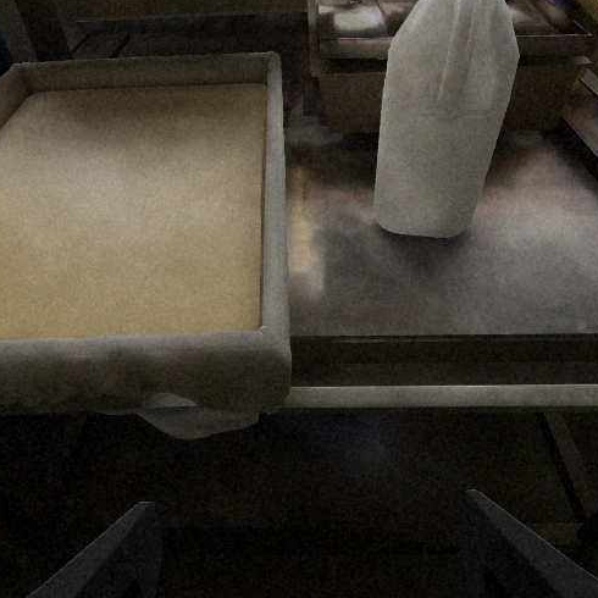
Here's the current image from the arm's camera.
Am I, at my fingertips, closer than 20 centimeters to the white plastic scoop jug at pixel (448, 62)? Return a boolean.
False
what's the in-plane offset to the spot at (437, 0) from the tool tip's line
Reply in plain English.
11 centimeters to the right and 16 centimeters up, then it's aligned.
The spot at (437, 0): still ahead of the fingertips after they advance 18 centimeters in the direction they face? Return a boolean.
True
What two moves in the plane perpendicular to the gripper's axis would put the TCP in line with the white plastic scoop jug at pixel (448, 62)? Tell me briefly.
Move 12 centimeters to the right and 11 centimeters up.
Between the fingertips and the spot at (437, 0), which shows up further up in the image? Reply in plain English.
In the image, the spot at (437, 0) appears further up.
